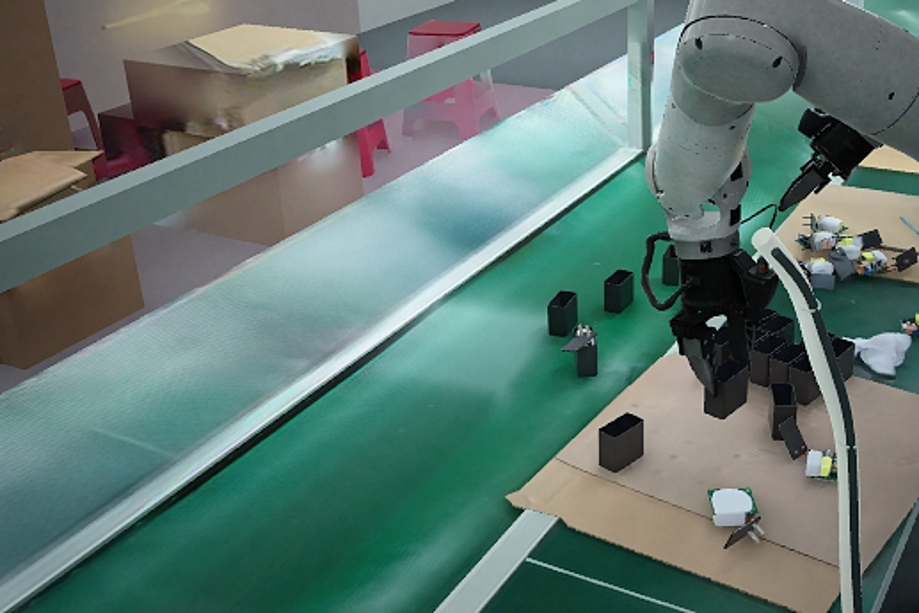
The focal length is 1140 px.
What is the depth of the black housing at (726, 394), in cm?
140.0
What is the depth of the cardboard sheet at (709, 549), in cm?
129.9
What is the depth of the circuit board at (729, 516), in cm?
127.0
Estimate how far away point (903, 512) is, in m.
1.263
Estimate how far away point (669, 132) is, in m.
1.101
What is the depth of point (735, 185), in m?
1.220
